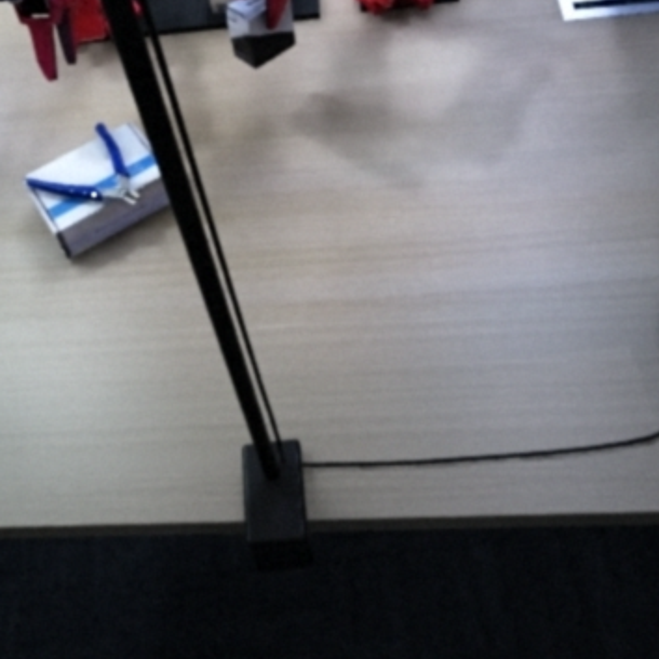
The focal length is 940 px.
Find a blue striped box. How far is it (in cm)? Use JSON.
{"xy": [92, 166], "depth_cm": 98.3}
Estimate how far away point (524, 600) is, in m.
1.420
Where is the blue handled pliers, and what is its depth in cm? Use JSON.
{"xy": [45, 185], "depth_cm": 96.2}
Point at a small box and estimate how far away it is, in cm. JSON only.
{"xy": [257, 47], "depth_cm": 98.0}
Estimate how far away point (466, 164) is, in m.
0.975
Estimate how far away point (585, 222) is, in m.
0.910
